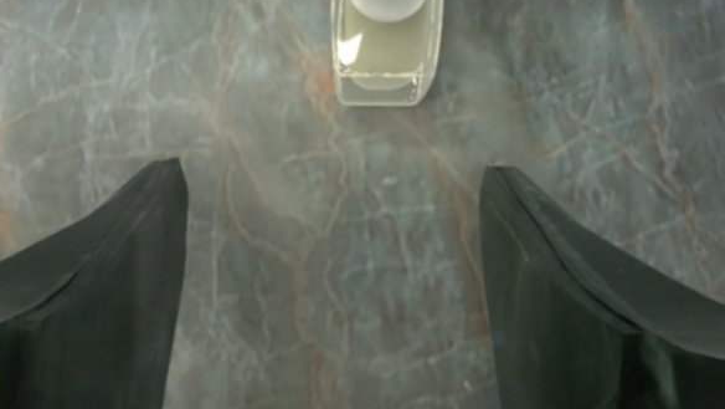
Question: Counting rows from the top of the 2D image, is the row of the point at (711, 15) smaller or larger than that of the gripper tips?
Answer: smaller

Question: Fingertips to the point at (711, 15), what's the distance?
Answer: 9.7 cm

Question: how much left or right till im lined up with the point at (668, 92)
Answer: right: 7.5 cm

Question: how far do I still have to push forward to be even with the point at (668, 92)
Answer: 3.1 cm

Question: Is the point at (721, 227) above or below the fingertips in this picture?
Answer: below

